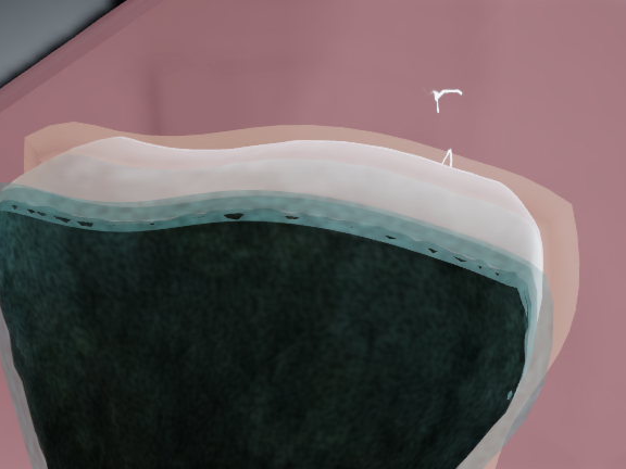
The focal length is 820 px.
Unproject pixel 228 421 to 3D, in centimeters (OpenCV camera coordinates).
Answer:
(-0.7, 1.6, 6.8)

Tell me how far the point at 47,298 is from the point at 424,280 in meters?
0.032

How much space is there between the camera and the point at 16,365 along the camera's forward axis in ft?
0.234

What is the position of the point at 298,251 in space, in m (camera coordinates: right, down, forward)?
(-0.001, 0.001, 0.062)

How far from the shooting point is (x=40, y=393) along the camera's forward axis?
0.234 ft

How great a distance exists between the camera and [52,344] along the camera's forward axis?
0.070 metres

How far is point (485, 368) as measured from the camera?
6.4cm

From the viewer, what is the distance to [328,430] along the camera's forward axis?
67 millimetres

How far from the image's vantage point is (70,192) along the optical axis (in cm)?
7.1

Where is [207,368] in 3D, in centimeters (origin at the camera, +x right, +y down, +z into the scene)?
(-0.9, 1.1, 6.7)

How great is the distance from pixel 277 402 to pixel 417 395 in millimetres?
11

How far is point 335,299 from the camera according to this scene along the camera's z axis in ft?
0.207

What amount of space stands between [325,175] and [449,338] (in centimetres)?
1.8

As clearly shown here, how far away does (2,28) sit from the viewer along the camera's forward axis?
0.411ft

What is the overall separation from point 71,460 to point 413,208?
3.9 centimetres

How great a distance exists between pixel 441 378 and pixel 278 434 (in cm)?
1.4

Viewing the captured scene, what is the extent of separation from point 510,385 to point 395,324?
0.033 ft

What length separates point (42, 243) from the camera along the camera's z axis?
0.067 metres
